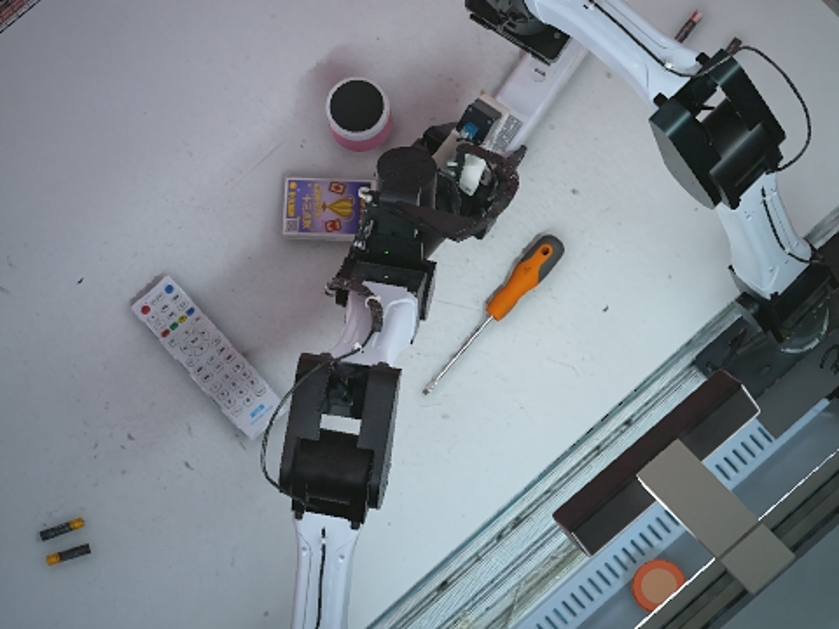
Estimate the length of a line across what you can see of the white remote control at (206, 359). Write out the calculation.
Actual size ≈ 4.9 cm
Edge pixels: (190, 374), (228, 340)
Size in pixels = √((228 − 190)² + (374 − 340)²) = 51 px
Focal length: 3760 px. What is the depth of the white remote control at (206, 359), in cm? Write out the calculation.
Distance from the camera = focal length × actual size ÷ size in pixels = 3760 × 4.9 ÷ 51 = 361.3 cm
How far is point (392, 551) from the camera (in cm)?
361.1
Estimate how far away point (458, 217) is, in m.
3.463
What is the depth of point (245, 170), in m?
3.703
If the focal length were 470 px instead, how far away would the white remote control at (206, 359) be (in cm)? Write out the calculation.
Distance from the camera = focal length × actual size ÷ size in pixels = 470 × 4.9 ÷ 51 = 45.2 cm
